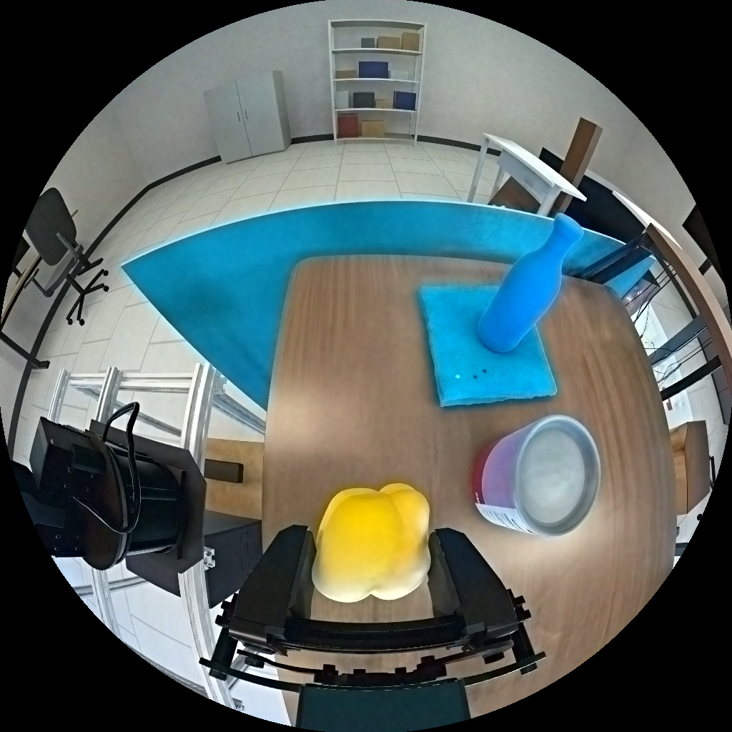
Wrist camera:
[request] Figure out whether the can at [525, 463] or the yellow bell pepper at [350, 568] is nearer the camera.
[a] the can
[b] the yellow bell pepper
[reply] b
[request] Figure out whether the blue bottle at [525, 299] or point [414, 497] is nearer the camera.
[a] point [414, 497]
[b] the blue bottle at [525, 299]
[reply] a
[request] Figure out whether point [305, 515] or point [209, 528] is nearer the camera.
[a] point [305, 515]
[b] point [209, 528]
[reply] a
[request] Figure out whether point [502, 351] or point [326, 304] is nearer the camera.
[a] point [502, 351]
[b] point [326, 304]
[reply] a
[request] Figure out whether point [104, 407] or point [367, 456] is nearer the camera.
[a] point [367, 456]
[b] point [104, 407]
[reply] a
